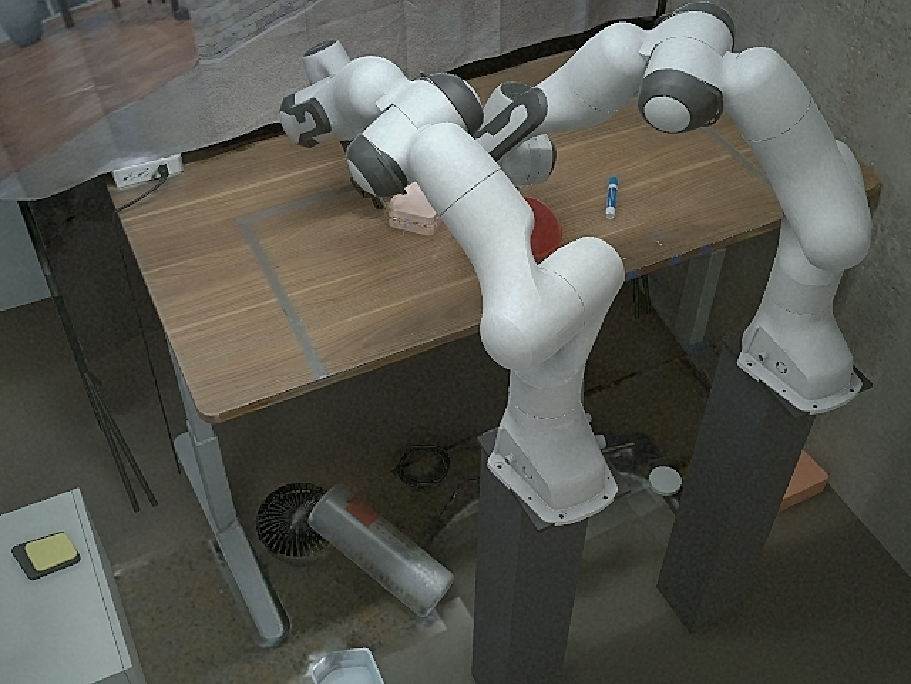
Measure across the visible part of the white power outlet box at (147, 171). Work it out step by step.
Physical size: about 14.2 cm
Opposite edges: (113, 180), (181, 163)
Size in pixels = sqrt((181 - 113)^2 + (180 - 163)^2) = 70 px
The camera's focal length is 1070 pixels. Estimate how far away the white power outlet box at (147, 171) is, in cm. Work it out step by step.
Depth = focal length * physical size / size in pixels = 1070 * 14.2 / 70 = 217.1 cm
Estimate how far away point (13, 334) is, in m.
3.133
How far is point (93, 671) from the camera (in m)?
2.093
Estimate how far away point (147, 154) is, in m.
2.191
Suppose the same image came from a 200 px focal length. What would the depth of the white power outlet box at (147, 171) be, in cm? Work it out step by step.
Depth = focal length * physical size / size in pixels = 200 * 14.2 / 70 = 40.6 cm
